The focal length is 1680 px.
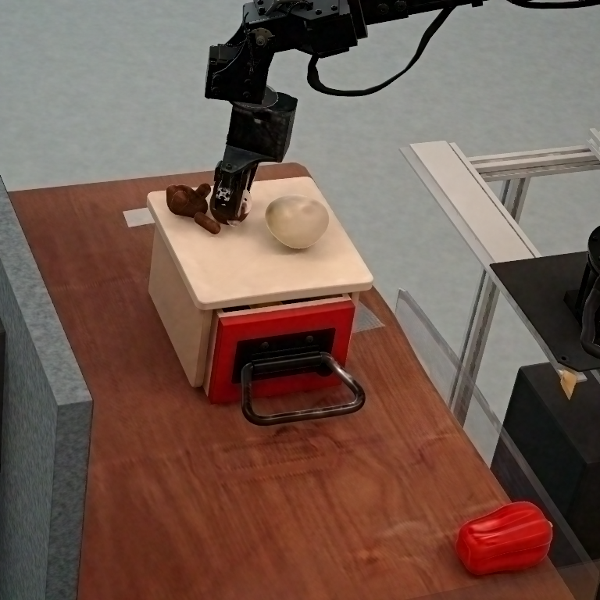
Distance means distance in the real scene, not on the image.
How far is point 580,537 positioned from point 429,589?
0.62 meters

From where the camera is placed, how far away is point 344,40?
4.127 feet

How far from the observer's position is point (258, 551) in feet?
4.11

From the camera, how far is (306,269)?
136.3cm

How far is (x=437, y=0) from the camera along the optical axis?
50.09 inches

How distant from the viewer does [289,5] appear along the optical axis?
126.6 cm

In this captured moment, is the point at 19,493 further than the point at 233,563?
No

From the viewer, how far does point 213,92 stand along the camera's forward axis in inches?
51.09

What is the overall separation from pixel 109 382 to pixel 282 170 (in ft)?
1.20

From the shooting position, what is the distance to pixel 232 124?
133.1cm

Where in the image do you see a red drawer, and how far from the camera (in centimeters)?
(306, 339), 135.8 centimeters

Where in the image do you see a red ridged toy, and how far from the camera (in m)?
(501, 541), 1.248 m

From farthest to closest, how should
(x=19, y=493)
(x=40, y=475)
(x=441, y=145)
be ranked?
(x=441, y=145) → (x=19, y=493) → (x=40, y=475)

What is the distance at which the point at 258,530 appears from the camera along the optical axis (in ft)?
4.16

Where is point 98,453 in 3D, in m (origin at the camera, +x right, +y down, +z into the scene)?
(-0.157, 0.120, 1.310)

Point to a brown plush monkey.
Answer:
(180, 196)

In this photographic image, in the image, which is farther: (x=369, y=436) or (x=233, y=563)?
(x=369, y=436)

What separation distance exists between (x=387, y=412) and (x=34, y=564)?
1.463 feet

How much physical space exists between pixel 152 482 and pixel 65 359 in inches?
14.65

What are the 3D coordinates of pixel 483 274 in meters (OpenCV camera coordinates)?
(0.201, -0.028, 1.830)
